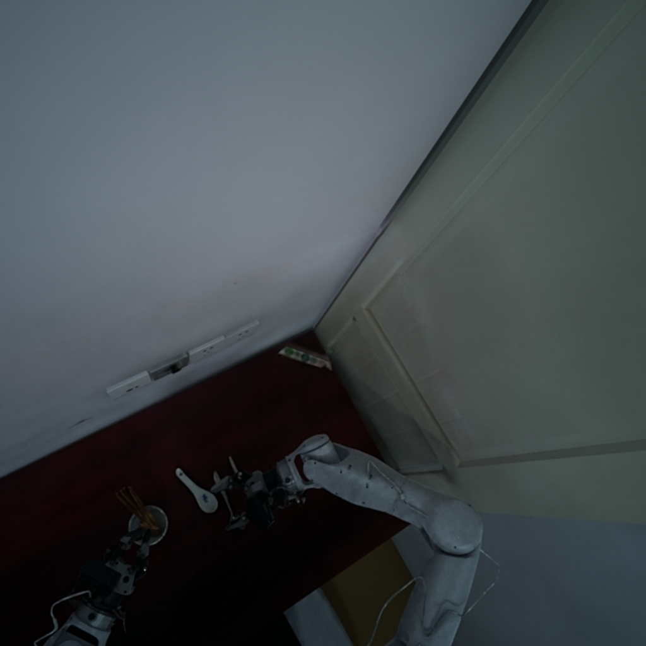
[INFO] range to the white wall socket panel seen at column 220, row 341: 1051 millimetres.
[INFO] range to the white ceramic spoon seen at column 207, row 498: 1260 millimetres.
[INFO] range to the thin flat strip seen at column 301, row 358: 1439 millimetres.
[INFO] range to the spot at column 450, row 512: 919 millimetres.
[INFO] range to the spot at column 154, row 512: 1225 millimetres.
[INFO] range to the spot at column 422, row 632: 797 millimetres.
